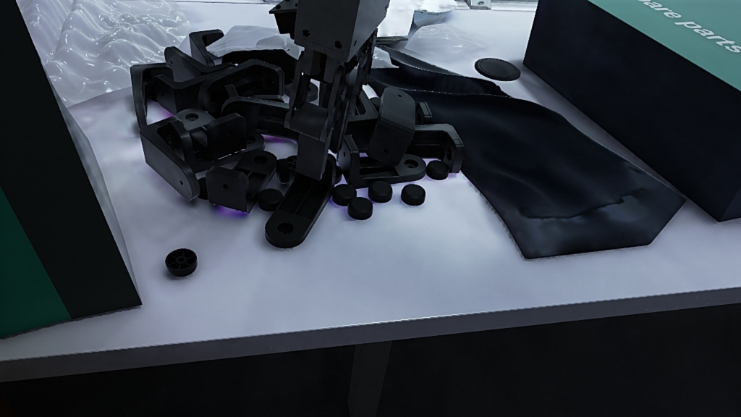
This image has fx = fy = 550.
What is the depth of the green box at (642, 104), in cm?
60.2
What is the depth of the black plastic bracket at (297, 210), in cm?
48.8
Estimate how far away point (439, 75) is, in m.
0.66
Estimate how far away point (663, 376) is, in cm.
127.7
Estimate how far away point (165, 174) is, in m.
0.49
